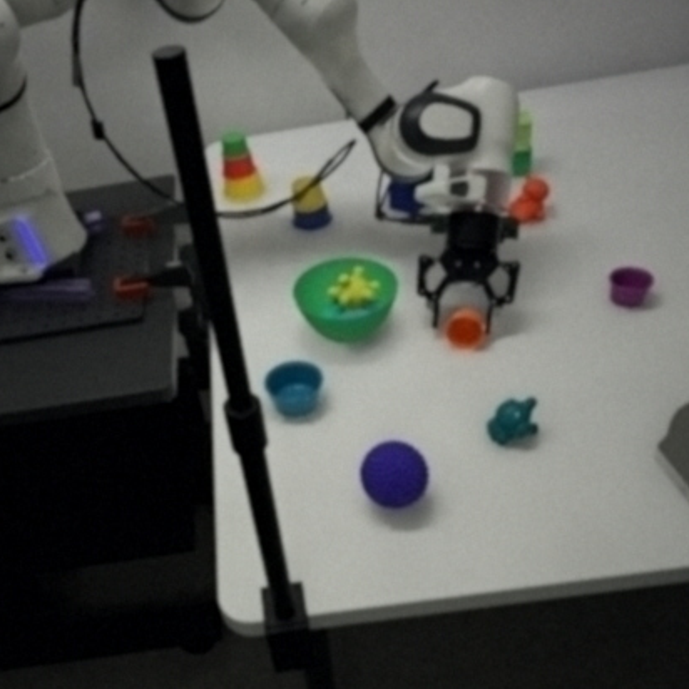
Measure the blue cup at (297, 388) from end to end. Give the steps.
Physical size: about 8.2 cm
Opposite edges: (264, 388), (320, 388)
Size in the image = 320 - 264 = 56 px
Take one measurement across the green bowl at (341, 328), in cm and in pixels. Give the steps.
Physical size: about 15.2 cm
Opposite edges: (294, 300), (394, 300)
Size in the image = 394 - 294 = 100 px
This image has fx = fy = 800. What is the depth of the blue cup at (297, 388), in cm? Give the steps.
Distance from the camera = focal length * physical size / size in the image = 800 * 8.2 / 56 = 117.1 cm
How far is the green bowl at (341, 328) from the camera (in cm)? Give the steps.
Distance from the camera = focal length * physical size / size in the image = 800 * 15.2 / 100 = 121.6 cm
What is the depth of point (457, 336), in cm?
115.0
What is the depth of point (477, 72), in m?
1.71
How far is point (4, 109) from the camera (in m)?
1.03
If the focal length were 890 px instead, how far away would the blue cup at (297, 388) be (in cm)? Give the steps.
Distance from the camera = focal length * physical size / size in the image = 890 * 8.2 / 56 = 130.3 cm
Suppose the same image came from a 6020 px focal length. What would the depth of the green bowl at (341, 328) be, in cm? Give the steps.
Distance from the camera = focal length * physical size / size in the image = 6020 * 15.2 / 100 = 915.0 cm
